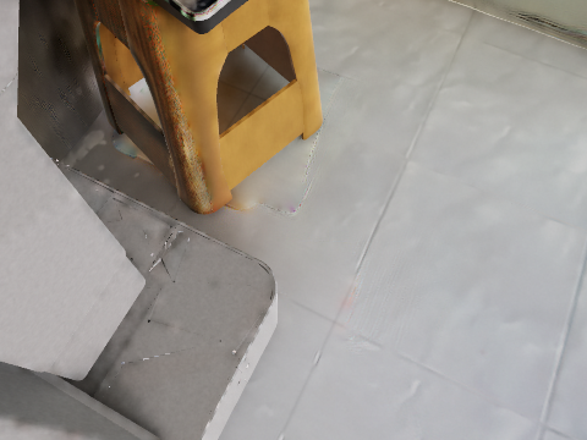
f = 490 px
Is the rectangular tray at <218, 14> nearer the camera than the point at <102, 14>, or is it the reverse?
That would be the rectangular tray at <218, 14>.
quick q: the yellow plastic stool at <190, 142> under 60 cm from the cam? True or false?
False.
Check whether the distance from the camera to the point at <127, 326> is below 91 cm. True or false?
True.
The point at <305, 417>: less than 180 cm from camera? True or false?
True.
